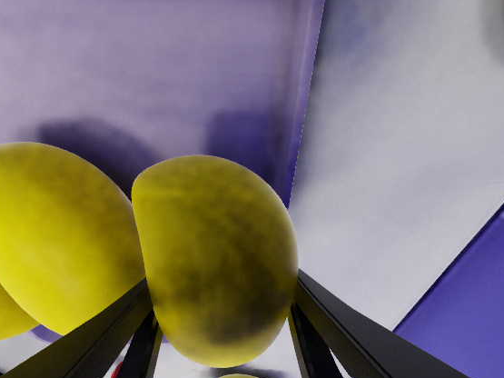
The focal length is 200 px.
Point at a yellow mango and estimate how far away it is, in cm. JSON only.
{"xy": [226, 287], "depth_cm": 5.7}
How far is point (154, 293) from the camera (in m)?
0.069
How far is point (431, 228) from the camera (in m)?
0.136
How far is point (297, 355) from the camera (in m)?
0.078
